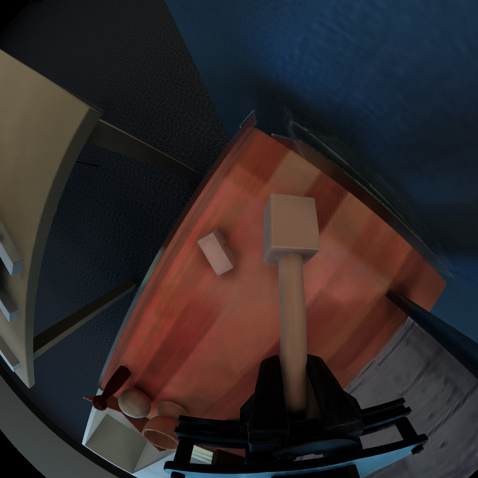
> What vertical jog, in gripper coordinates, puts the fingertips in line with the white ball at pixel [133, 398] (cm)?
12 cm down
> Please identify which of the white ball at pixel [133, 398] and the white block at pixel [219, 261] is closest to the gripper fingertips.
The white block
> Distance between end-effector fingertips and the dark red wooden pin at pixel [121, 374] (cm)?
21 cm
